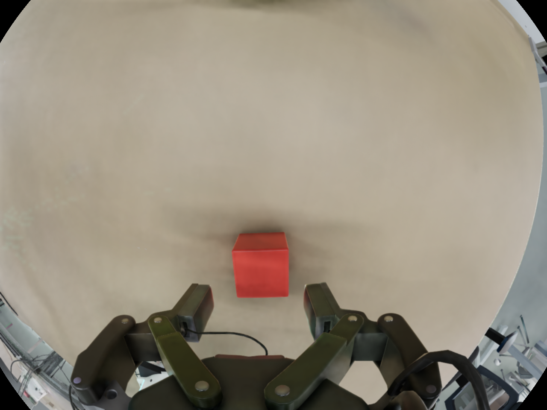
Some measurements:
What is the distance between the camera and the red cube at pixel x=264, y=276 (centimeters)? Around 18.7 centimetres.
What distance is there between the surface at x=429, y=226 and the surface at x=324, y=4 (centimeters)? Around 30.9 centimetres.
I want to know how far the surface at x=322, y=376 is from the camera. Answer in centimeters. Around 5.9 centimetres.
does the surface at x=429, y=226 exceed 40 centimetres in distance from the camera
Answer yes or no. No.
